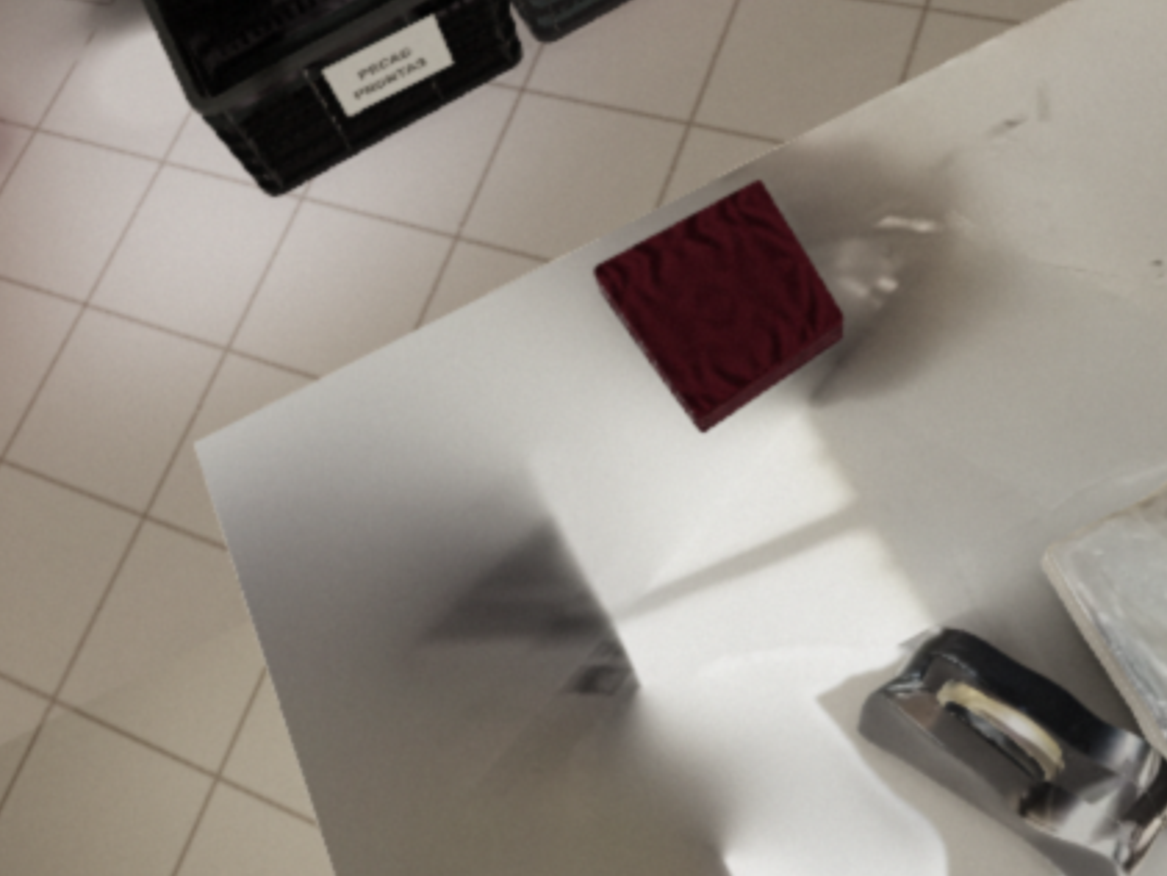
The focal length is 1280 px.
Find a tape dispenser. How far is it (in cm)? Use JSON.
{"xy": [1065, 813], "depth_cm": 85.0}
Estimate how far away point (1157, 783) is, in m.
0.838
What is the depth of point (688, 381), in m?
1.057
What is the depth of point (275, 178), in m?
2.242
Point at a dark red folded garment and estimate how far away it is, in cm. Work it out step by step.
Pixel: (708, 342)
Edge pixels: (643, 347), (798, 244)
Span in pixels = √((798 - 643)² + (347 - 244)²) = 186 px
Physical span ≈ 15.7 cm
Distance from the camera = focal length × physical span / span in pixels = 1280 × 15.7 / 186 = 108.0 cm
